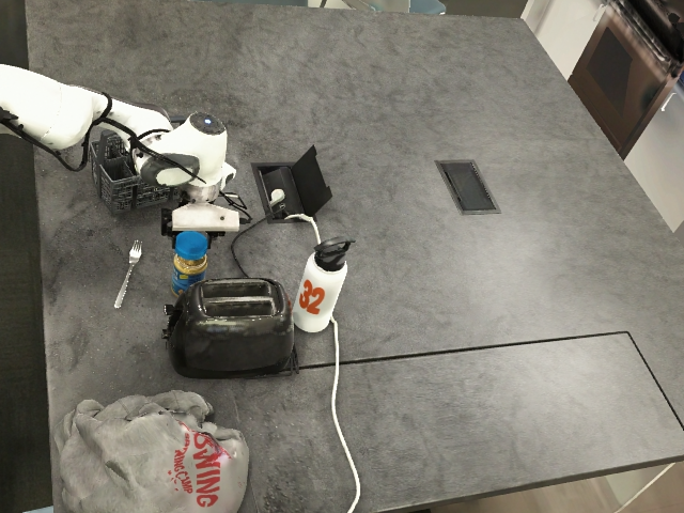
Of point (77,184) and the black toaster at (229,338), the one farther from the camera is point (77,184).
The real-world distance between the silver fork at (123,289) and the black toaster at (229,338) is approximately 0.34 m.
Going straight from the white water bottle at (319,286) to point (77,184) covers 0.71 m.
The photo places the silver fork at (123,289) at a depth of 1.86 m.
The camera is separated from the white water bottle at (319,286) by 1.78 m.
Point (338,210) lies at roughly 2.20 m from the camera.
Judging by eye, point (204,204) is 1.63 m from the camera.
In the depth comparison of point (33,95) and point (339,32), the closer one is point (33,95).
